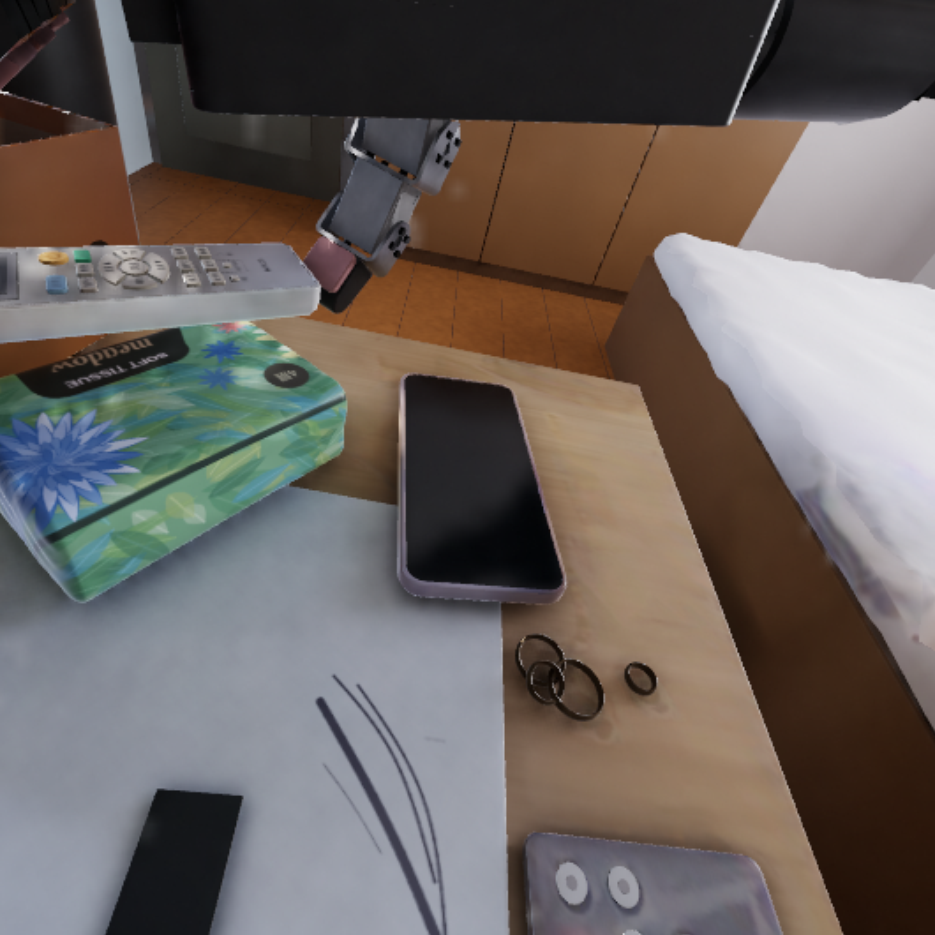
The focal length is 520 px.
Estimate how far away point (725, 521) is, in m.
1.101
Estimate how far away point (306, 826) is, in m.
0.170
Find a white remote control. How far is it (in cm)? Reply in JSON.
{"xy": [180, 286], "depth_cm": 20.0}
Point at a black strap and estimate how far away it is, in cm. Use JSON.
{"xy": [198, 838], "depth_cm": 16.1}
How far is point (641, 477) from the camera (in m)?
0.333
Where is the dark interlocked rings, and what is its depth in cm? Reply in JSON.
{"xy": [530, 685], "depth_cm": 21.2}
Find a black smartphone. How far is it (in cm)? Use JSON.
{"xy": [445, 547], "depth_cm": 24.7}
